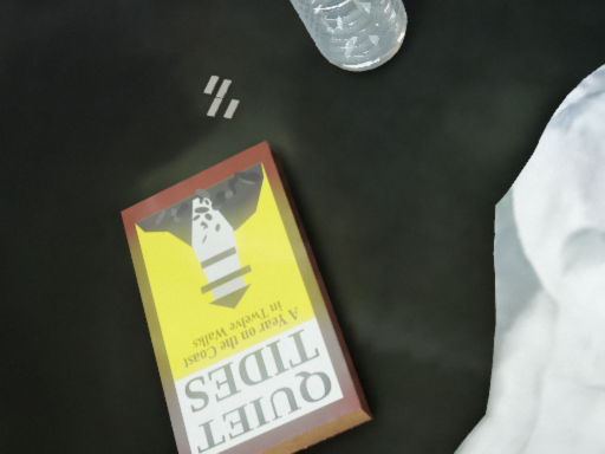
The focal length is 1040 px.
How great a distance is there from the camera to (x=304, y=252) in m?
0.599

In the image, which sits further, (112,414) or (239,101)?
(239,101)

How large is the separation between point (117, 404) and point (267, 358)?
0.352ft

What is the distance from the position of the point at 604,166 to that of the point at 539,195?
0.120 ft

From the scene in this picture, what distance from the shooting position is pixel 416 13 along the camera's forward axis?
677mm

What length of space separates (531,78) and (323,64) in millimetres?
140

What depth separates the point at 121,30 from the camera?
30.41 inches

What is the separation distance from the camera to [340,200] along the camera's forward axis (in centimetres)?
63.2

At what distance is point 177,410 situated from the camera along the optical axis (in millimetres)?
582

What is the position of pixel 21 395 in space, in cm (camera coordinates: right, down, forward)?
(-17.5, 10.5, 65.1)

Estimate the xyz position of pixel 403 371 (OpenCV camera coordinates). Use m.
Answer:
(0.055, 0.078, 0.566)

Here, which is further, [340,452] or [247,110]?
[247,110]

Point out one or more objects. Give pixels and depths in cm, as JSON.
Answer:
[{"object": "yellow book", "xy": [238, 303], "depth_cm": 60.0}]

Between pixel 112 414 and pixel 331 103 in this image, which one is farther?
pixel 331 103

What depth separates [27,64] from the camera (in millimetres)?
793

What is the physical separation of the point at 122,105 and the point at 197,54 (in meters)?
0.064

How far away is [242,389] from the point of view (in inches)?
22.56

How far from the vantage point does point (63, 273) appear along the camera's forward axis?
0.685 metres
